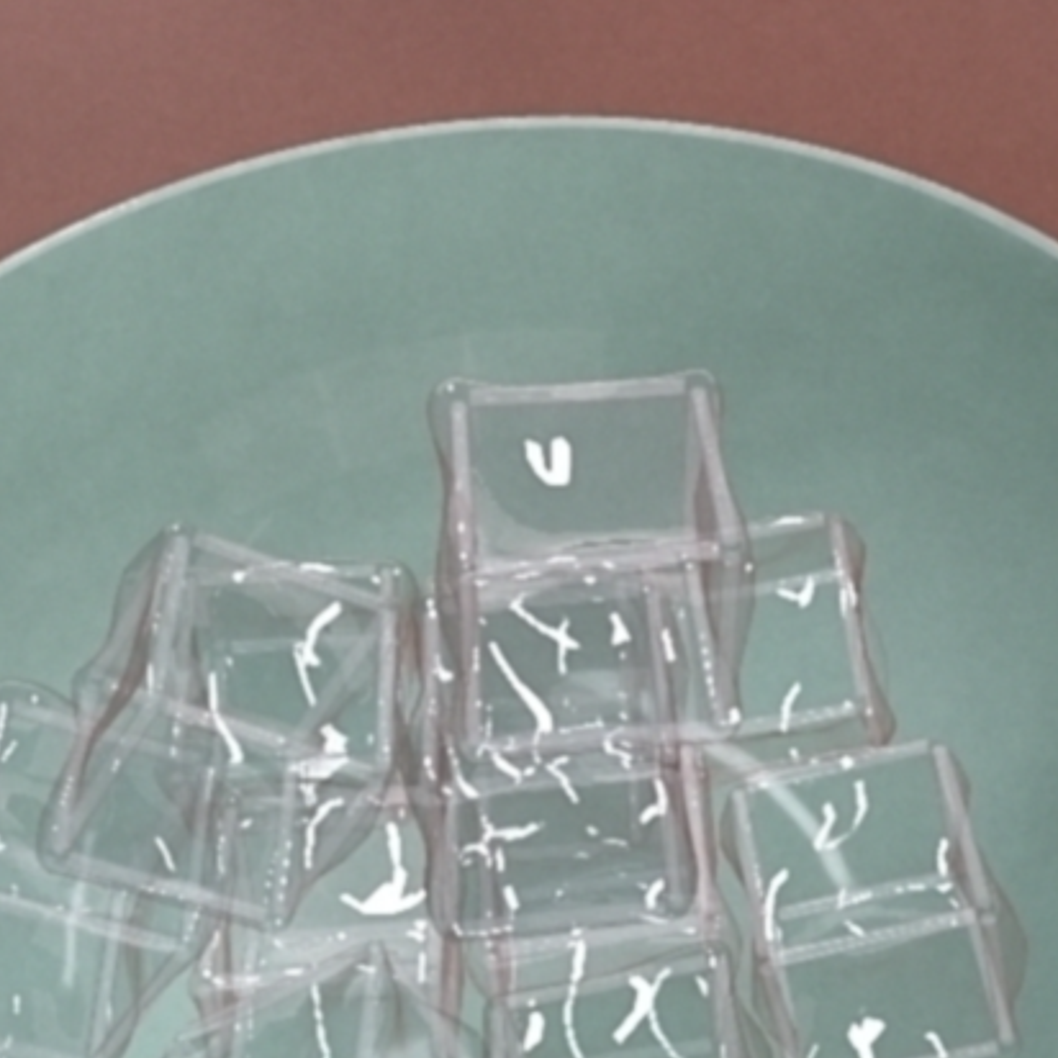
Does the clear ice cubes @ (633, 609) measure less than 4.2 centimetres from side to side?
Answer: yes
